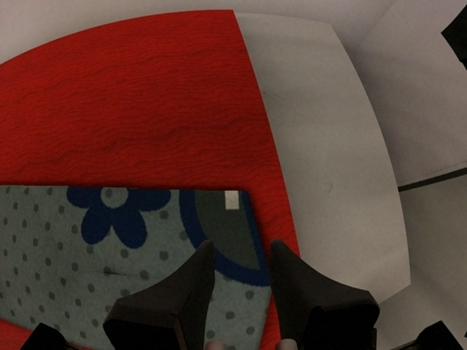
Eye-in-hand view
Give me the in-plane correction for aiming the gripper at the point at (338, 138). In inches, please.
Right 6.5 in; up 1.6 in.
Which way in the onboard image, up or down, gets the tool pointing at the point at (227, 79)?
Up.
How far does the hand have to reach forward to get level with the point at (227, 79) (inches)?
6.6 in.
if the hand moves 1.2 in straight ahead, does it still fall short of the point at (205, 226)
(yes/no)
Yes.
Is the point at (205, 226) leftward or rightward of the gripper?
Left.
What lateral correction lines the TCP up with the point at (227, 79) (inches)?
Left 0.6 in.
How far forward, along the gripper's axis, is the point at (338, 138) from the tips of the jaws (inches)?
9.9 in.
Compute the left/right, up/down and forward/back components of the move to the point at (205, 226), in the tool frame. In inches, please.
Left 1.2 in; down 0.8 in; forward 2.9 in.
